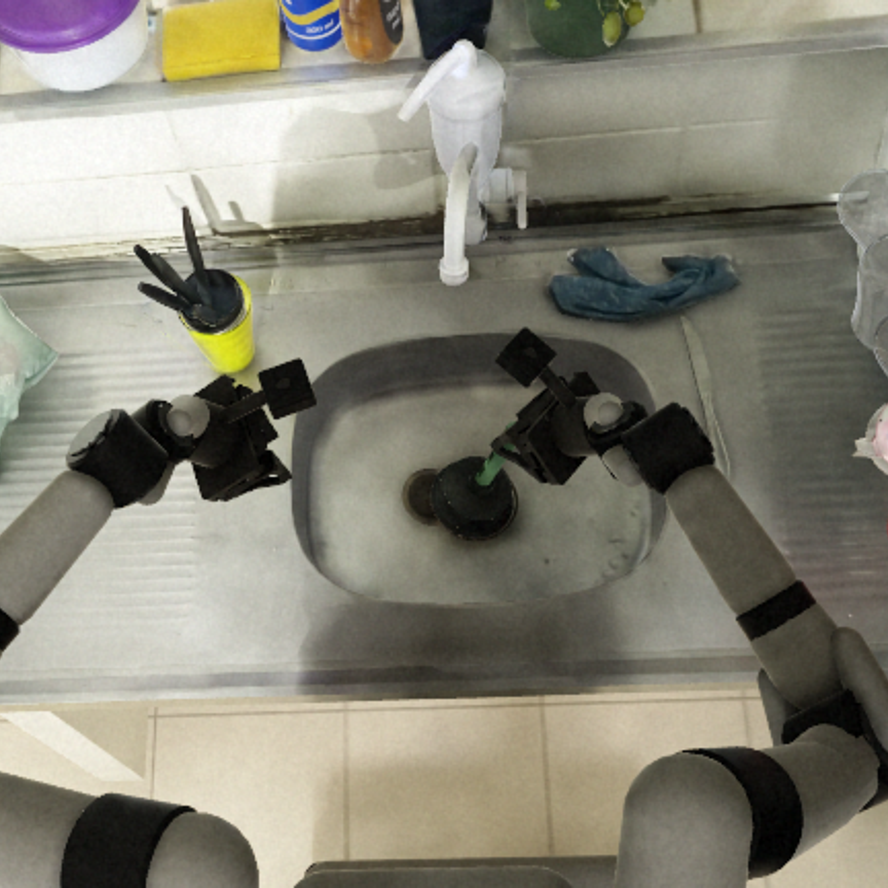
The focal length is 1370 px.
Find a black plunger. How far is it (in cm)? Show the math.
Location: (467, 500)
Edges: (462, 458), (482, 538)
Apparent size = sqrt((482 - 462)^2 + (538 - 458)^2) = 82 px
True size: about 9.3 cm
Distance = focal length * true size / apparent size = 1370 * 9.3 / 82 = 155.4 cm
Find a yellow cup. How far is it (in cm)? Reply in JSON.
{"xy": [218, 352], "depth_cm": 147.2}
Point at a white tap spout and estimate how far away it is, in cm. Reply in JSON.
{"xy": [471, 159], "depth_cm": 115.1}
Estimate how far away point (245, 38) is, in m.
1.32
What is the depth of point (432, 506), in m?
1.54
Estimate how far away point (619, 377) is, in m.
1.52
